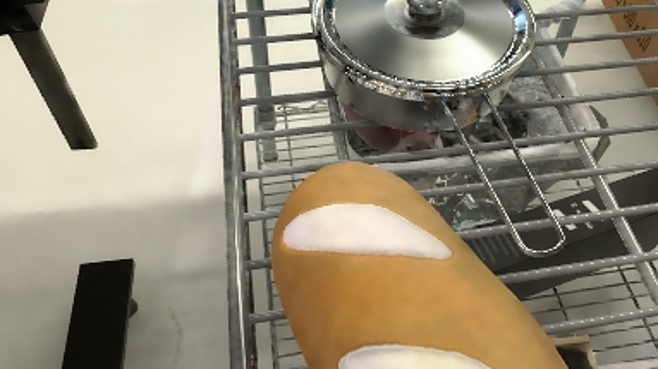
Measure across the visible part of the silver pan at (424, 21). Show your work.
Actual size ≈ 9.7 cm
Opposite edges: (313, 21), (536, 21)
Apparent size = 536 − 313 = 223 px
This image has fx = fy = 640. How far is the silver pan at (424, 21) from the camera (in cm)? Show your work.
Distance = focal length × actual size / apparent size = 640 × 9.7 / 223 = 27.8 cm
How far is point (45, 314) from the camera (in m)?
0.924
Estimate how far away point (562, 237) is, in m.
0.210
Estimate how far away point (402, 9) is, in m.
0.282
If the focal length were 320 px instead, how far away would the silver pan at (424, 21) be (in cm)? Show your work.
Distance = focal length × actual size / apparent size = 320 × 9.7 / 223 = 13.9 cm
